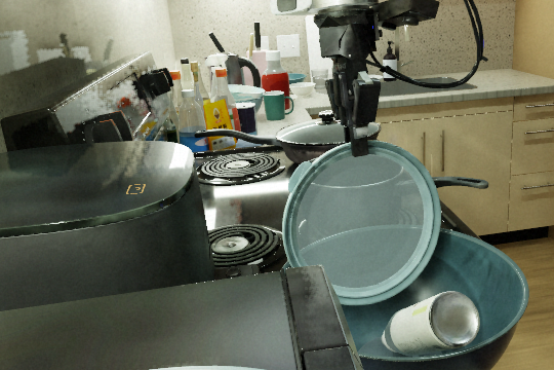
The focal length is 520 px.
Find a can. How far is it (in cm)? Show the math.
Pixel: (456, 328)
Endpoints: (423, 301), (436, 351)
Size in the image = sqrt((436 - 423)^2 + (351 - 301)^2) = 52 px
Physical size ≈ 5.1 cm
Distance from the camera = focal length * physical size / size in the image = 520 * 5.1 / 52 = 51.0 cm
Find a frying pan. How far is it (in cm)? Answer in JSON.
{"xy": [295, 153], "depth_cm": 123.9}
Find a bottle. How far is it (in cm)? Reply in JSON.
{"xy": [220, 75], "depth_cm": 151.6}
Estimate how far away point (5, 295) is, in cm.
40.7
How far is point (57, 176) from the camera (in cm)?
51.3
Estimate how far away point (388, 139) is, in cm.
240.0
